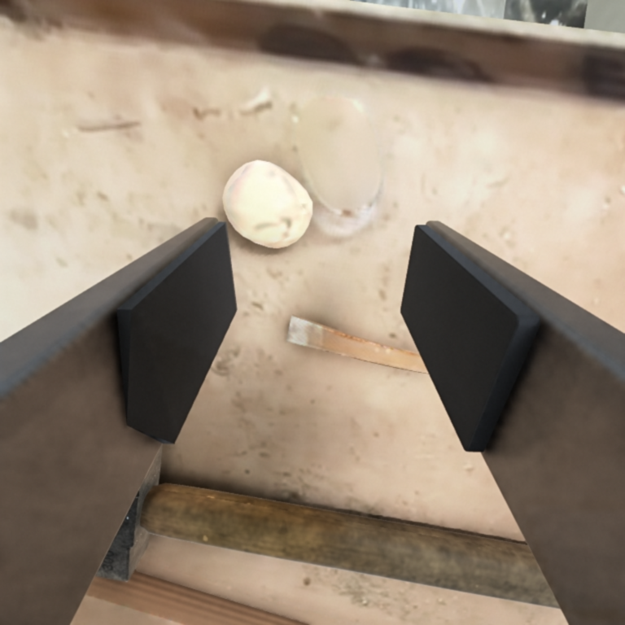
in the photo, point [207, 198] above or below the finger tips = above
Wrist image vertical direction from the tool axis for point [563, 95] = up
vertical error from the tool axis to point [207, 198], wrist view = up: 1 cm
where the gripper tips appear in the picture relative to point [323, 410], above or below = above
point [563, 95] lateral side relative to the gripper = right
